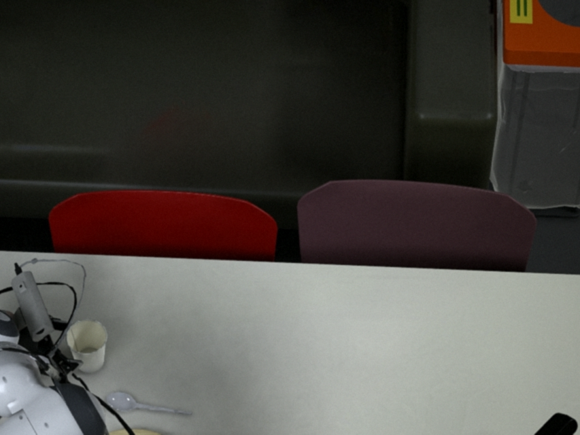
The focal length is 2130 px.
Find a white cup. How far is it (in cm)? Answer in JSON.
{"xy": [92, 337], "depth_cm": 403.3}
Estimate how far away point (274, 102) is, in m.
4.901
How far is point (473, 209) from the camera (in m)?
4.258
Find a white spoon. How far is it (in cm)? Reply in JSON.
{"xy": [126, 402], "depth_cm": 399.3}
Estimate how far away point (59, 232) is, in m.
4.294
